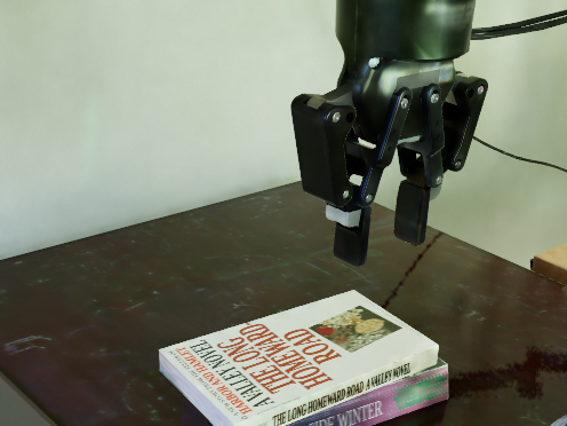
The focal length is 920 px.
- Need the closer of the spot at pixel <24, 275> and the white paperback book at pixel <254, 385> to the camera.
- the white paperback book at pixel <254, 385>
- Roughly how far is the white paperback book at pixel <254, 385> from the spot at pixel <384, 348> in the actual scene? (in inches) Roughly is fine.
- 4 in
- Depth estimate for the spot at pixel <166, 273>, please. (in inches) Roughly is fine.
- 35 in
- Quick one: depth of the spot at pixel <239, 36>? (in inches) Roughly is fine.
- 41 in
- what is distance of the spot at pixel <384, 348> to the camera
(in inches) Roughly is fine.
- 26 in
